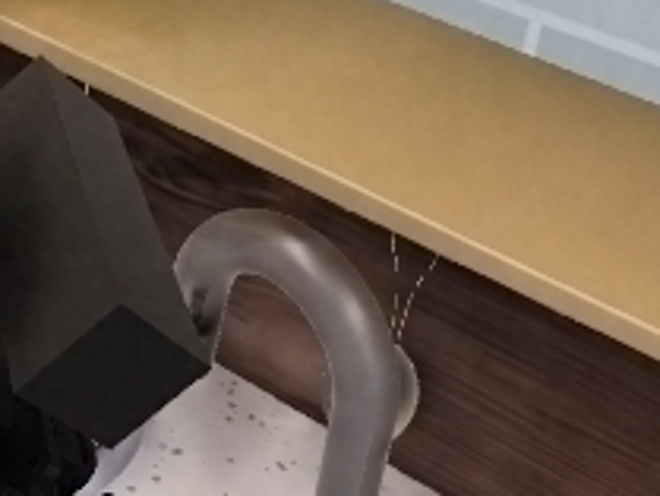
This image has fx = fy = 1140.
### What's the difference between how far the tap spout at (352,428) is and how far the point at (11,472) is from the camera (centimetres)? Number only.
10.8

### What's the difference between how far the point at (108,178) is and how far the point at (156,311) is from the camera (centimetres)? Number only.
3.1

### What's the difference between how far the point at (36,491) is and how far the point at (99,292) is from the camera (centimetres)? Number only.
4.3

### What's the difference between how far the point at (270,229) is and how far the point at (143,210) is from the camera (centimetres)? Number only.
11.2

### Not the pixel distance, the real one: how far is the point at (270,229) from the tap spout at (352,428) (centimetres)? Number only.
6.6

